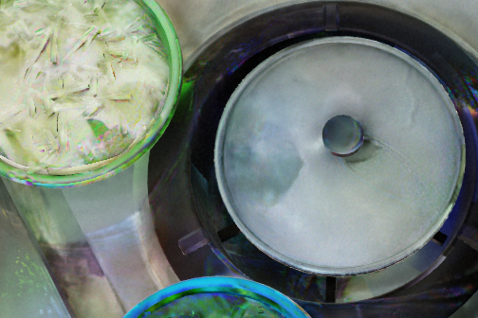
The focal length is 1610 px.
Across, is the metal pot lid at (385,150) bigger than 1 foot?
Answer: No.
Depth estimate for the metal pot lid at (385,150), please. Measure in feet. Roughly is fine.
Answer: 5 feet.
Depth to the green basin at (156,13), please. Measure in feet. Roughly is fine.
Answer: 5 feet.
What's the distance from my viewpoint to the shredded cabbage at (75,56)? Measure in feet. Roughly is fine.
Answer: 5 feet.
